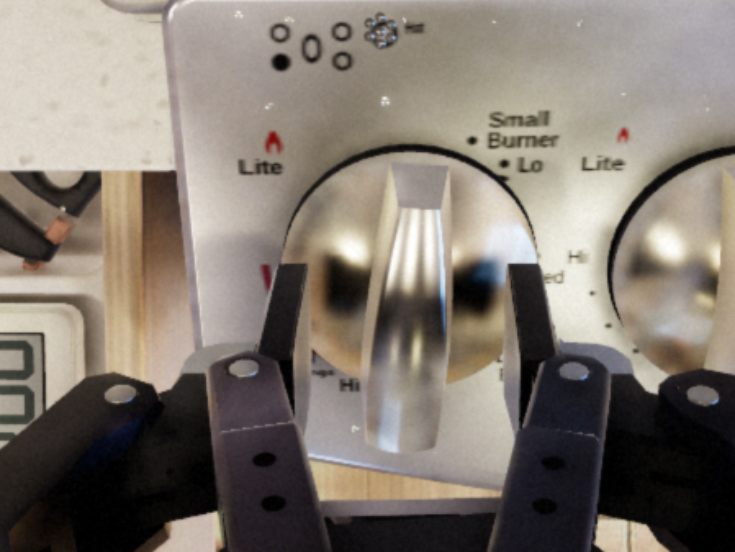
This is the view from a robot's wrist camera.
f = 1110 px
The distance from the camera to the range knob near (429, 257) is 199 mm.
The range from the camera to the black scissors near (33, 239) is 371 mm.
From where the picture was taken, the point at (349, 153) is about 227 mm away.
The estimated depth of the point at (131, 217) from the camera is 322 mm.
